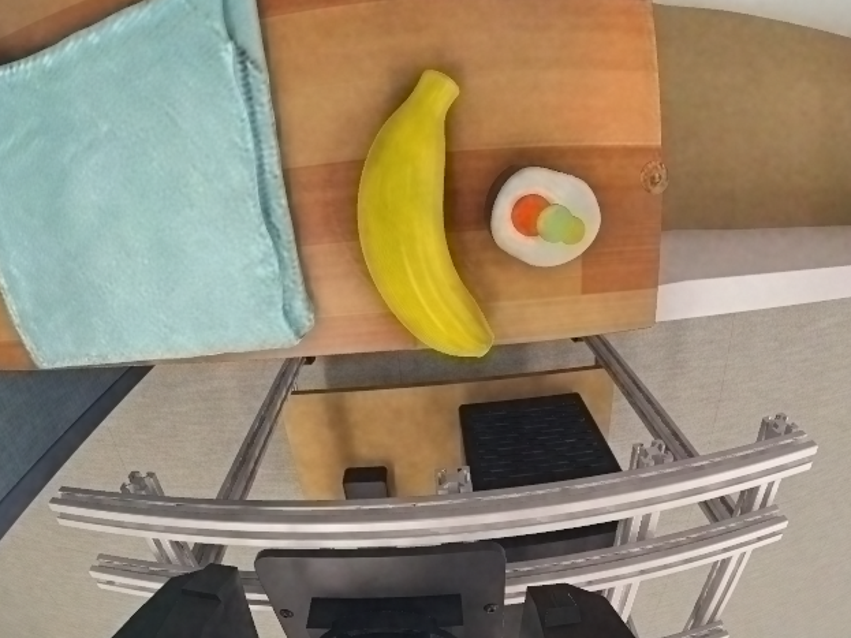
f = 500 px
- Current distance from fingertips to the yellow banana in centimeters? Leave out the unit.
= 11.5
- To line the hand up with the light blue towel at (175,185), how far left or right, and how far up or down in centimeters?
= left: 8.4 / up: 7.3
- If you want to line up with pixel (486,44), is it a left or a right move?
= right
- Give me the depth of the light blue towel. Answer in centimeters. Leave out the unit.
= 16.9
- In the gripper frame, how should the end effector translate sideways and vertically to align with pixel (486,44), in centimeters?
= right: 3.1 / up: 12.3
